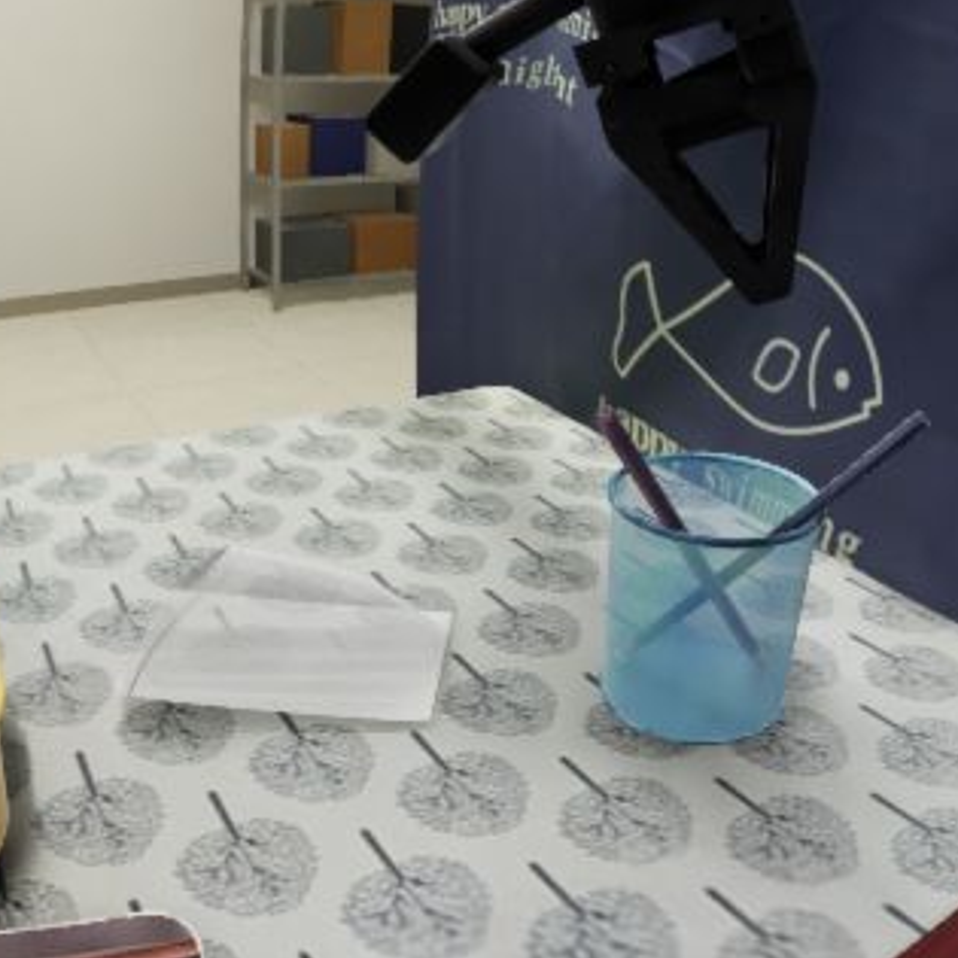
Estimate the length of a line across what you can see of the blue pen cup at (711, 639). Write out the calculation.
Physical size ≈ 12.9 cm
Edges: (708, 744), (717, 453)
Size in the image = √((717 - 708)² + (744 - 453)²) = 291 px
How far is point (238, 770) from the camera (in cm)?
35.8
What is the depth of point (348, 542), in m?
0.552
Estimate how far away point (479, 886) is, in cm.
31.4
